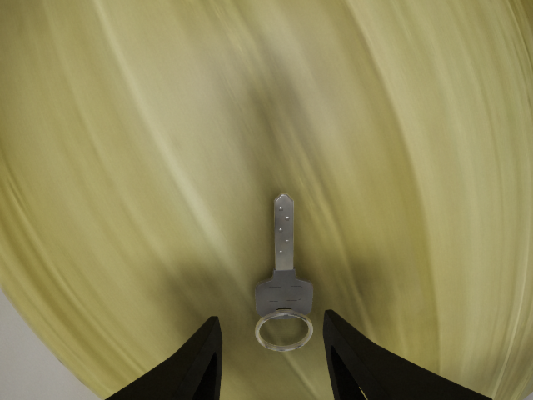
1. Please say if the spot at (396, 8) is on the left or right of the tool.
right
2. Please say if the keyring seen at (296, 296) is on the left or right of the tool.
right
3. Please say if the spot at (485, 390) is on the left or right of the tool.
right
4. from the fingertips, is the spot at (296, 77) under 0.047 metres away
no
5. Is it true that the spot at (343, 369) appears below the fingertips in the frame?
yes
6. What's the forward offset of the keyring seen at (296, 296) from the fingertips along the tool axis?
approximately 1.5 centimetres
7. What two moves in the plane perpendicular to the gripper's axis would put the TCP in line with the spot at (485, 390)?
right 22.9 centimetres and down 16.3 centimetres
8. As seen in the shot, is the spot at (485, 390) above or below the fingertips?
below
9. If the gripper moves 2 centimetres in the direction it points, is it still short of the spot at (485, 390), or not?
no
